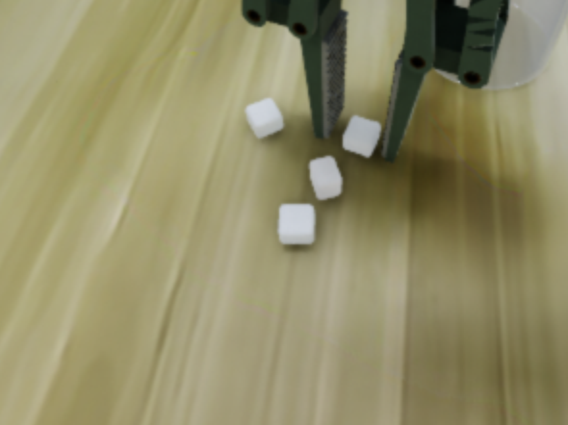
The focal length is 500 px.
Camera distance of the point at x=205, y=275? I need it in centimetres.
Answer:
23
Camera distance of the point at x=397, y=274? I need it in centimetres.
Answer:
23
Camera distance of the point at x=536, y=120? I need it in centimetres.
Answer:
26
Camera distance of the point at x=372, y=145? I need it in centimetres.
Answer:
24
